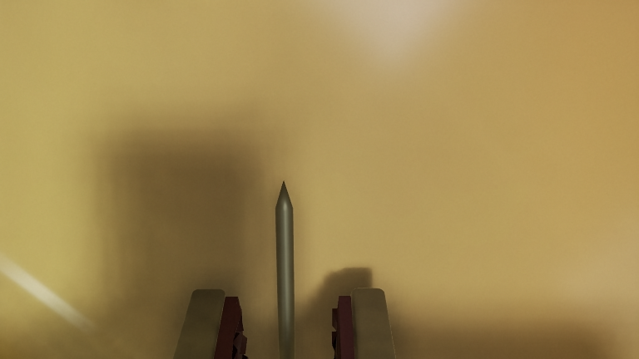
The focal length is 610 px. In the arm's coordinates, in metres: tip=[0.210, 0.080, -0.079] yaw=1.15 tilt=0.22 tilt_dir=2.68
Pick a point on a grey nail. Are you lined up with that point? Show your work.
Grey nail: pixel (281, 261)
Going straight down, the gripper lands at: (290, 319)
Offset right in the image: about -0.002 m
Offset up in the image: about 0.011 m
Image right, in the arm's axes = (cos(yaw), sin(yaw)) = (cos(1.15), sin(1.15)) = (0.408, 0.913)
Image up, in the arm's axes = (-sin(yaw), cos(yaw)) = (-0.913, 0.408)
Move = offset right * image right + offset up * image up = -0.002 * (0.408, 0.913) + 0.011 * (-0.913, 0.408) = (-0.011, 0.003) m
Goal = tip + move = (0.210, 0.080) + (-0.011, 0.003) = (0.199, 0.083) m
Distance to move = sqrt((-0.011)^2 + 0.003^2) = 0.011 m
Lined up (within 0.02 m)? 0.011 < 0.02, so yes
